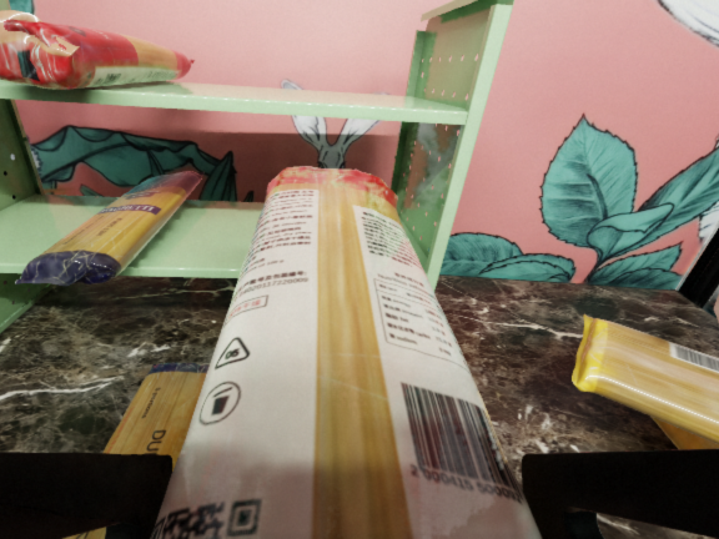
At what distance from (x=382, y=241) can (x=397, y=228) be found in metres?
0.026

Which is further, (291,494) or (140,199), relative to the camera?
(140,199)

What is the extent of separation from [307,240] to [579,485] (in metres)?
0.099

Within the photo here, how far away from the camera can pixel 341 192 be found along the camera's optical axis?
0.595ft

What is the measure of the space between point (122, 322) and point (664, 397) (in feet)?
1.773

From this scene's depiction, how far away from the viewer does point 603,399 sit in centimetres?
42.1

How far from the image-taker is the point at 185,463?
0.064 metres

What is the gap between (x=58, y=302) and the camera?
0.445 meters

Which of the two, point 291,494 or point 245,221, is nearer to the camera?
point 291,494

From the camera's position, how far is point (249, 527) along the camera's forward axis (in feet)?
0.172

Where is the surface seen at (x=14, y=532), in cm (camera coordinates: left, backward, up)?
(3.9, -3.7, -3.0)

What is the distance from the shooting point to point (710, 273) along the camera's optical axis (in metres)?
0.670

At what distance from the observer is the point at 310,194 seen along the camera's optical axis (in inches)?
6.81

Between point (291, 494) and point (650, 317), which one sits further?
point (650, 317)

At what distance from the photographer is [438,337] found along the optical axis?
102 mm

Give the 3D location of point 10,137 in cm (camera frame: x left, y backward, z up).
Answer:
(43.3, -39.9, 16.3)

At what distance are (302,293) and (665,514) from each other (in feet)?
0.262
